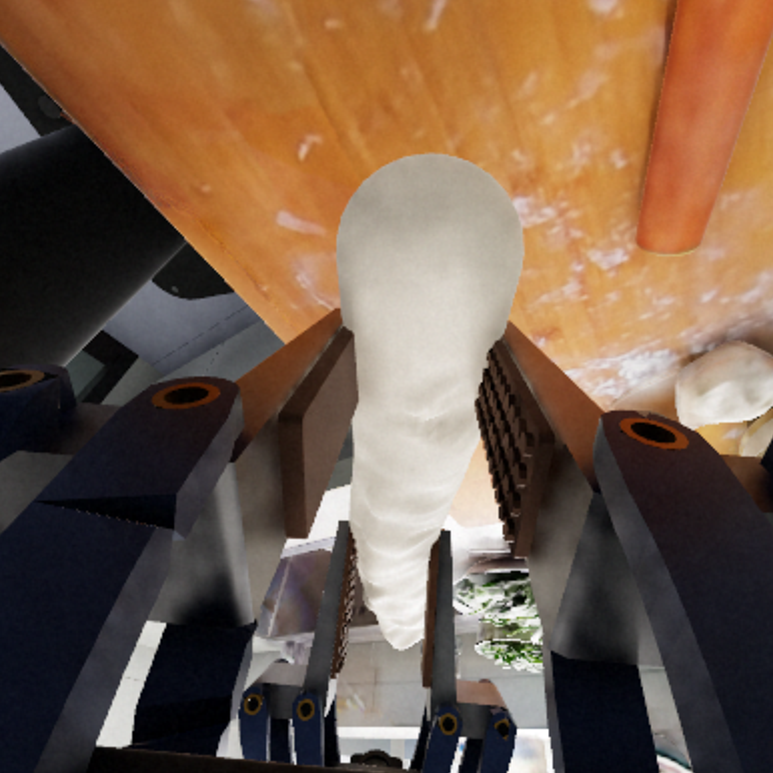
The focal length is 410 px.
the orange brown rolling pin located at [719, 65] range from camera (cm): 15
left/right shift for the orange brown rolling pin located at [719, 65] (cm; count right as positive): +11
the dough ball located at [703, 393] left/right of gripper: right
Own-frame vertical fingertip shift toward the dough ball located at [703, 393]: down
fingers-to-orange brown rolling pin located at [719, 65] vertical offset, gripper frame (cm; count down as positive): -8
